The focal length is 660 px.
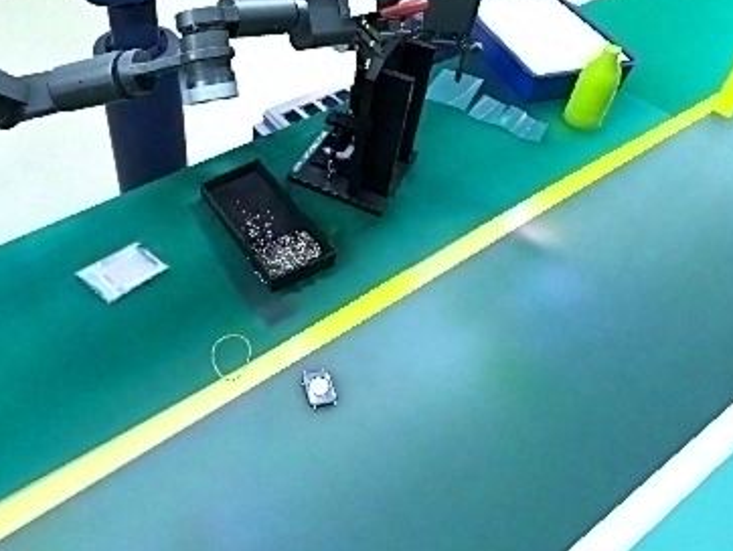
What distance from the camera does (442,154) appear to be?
1.229 meters

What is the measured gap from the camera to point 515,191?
1.191 metres

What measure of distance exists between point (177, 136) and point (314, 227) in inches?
22.38

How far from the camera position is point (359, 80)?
3.334ft

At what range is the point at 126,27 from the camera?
3.859 ft

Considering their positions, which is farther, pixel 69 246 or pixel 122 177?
pixel 122 177

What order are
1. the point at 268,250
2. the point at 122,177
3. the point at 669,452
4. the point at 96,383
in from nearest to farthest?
the point at 96,383 → the point at 669,452 → the point at 268,250 → the point at 122,177

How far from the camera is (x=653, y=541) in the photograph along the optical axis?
858 mm

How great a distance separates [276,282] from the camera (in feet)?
3.159

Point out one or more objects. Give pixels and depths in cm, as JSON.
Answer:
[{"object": "black press machine", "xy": [395, 114], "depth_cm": 98.2}, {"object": "small white packet", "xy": [102, 276], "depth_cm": 93.9}, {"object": "green bottle", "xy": [606, 69], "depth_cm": 123.1}, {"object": "black tray", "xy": [252, 179], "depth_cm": 111.9}]

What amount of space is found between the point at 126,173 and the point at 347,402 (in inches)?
33.67

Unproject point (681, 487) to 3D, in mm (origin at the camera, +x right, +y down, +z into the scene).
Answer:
(343, 229, 904)

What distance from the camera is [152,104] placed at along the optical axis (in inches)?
50.94

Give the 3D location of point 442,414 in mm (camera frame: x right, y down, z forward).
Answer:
(83, 165, 908)

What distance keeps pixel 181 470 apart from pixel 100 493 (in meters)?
0.096

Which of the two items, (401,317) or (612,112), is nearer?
(401,317)

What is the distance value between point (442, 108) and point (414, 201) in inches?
11.01

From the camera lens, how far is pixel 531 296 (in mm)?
1051
